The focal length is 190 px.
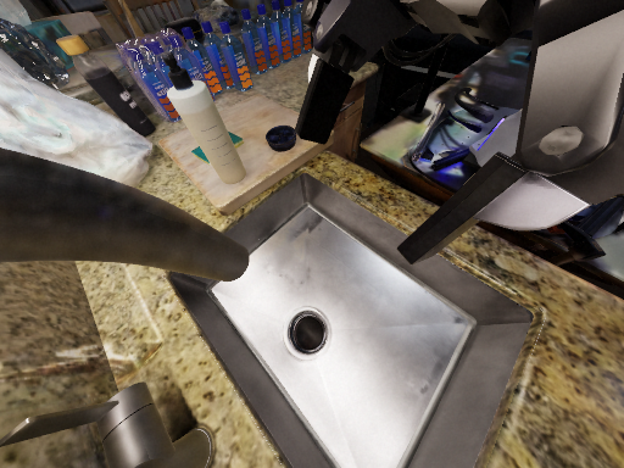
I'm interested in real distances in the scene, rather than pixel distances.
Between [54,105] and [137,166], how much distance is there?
155 millimetres

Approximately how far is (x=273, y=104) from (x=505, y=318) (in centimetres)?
80.7

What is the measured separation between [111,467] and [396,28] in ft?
1.29

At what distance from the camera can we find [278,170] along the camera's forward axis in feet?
1.46

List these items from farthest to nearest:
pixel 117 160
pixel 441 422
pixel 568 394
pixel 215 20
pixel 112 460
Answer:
pixel 215 20 > pixel 117 160 > pixel 441 422 > pixel 568 394 > pixel 112 460

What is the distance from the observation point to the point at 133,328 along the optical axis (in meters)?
0.31

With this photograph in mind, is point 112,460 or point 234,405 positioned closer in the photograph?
point 112,460

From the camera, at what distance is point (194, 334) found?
0.30 metres

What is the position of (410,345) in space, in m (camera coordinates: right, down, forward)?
(0.215, 0.244, 0.405)

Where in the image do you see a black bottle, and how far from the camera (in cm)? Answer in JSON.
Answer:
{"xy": [135, 120], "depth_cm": 58.7}

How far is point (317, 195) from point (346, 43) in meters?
0.46

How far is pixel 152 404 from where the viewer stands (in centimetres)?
21.4

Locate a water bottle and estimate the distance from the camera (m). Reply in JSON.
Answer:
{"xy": [235, 71], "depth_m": 0.689}

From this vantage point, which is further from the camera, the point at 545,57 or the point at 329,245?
the point at 329,245

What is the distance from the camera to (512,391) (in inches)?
9.58

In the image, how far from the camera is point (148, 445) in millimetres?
183

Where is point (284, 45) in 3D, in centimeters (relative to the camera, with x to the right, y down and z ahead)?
(-12.3, -84.3, 83.0)

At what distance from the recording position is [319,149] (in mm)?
504

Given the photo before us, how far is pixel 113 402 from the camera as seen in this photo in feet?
0.64

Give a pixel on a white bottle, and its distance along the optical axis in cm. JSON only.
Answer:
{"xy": [206, 124], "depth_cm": 31.5}
